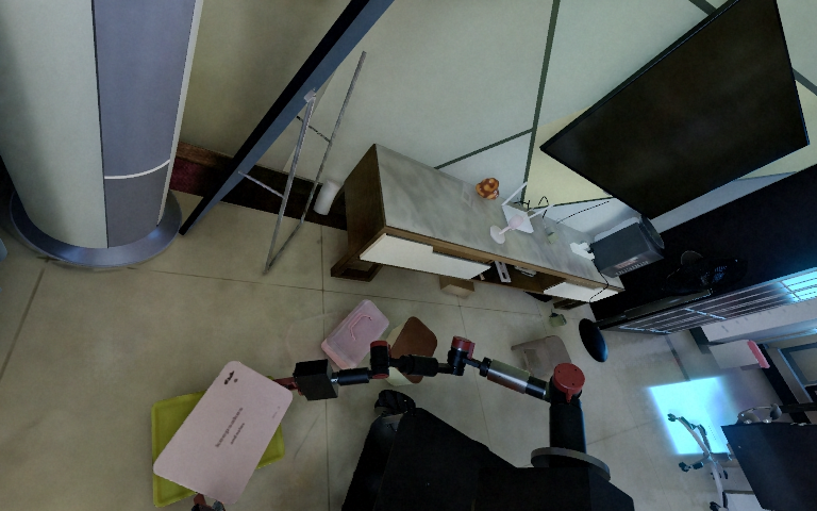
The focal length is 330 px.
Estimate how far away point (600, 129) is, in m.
1.31
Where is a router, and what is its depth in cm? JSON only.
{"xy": [527, 228], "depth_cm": 170.5}
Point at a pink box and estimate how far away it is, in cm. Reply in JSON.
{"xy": [357, 323], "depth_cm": 125.5}
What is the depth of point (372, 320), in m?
1.30
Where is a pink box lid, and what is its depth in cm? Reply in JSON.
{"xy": [214, 429], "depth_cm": 76.5}
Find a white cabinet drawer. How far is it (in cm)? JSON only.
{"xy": [424, 254], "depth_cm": 133.9}
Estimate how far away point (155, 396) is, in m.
0.91
